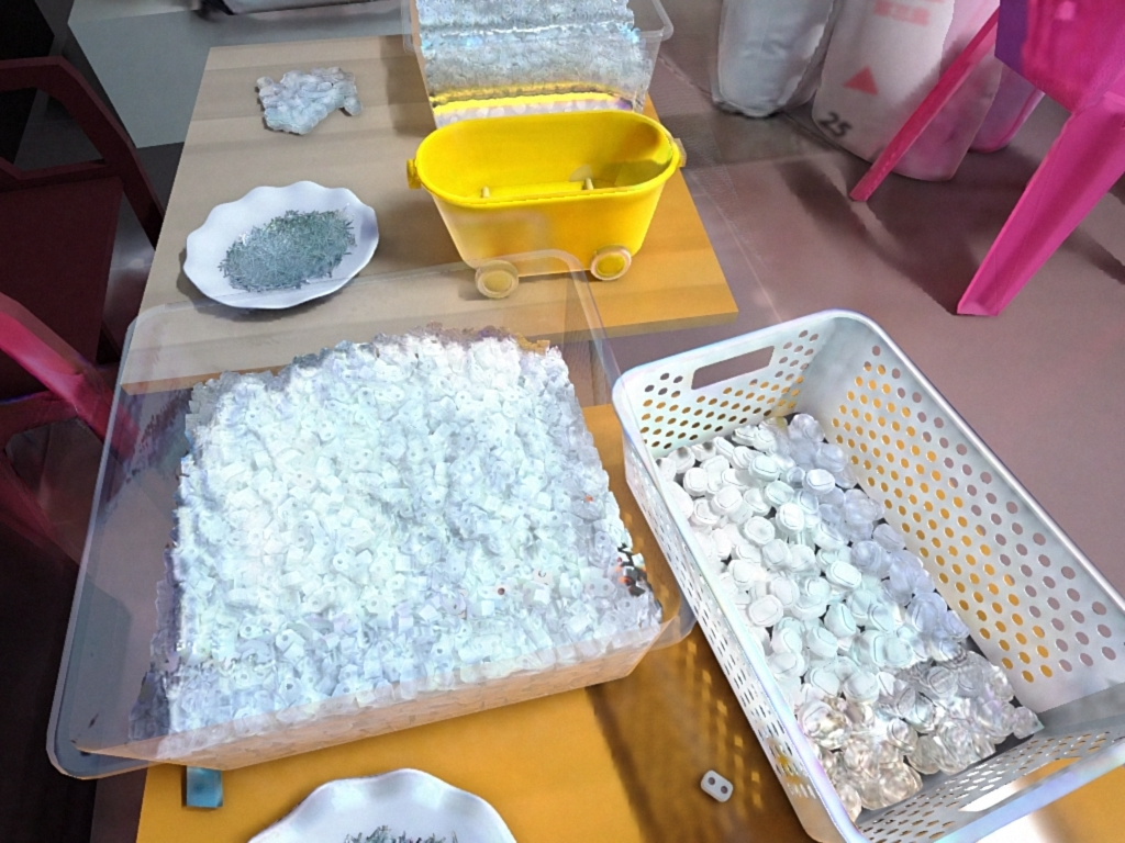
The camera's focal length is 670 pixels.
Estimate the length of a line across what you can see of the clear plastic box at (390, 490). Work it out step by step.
Physical span ≈ 30.9 cm
Edges: (80, 564), (641, 432)
Span in pixels = √((641 - 80)² + (564 - 432)²) = 576 px
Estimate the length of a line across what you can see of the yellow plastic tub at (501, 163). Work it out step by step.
Physical span ≈ 23.2 cm
Edges: (406, 167), (657, 200)
Span in pixels = √((657 - 406)² + (200 - 167)²) = 253 px
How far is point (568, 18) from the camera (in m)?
0.836
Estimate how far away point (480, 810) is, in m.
0.385
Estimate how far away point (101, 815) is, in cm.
83.5
